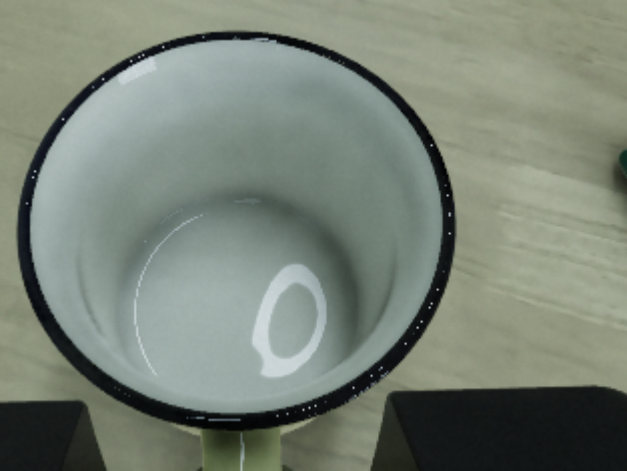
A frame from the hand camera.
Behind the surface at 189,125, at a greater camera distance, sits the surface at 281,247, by 0.04 meters.
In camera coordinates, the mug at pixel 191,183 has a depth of 0.21 meters.
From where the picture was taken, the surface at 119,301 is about 0.20 meters away.
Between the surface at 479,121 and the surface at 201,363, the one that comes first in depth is the surface at 201,363.
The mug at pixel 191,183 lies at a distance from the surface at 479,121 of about 0.12 meters.
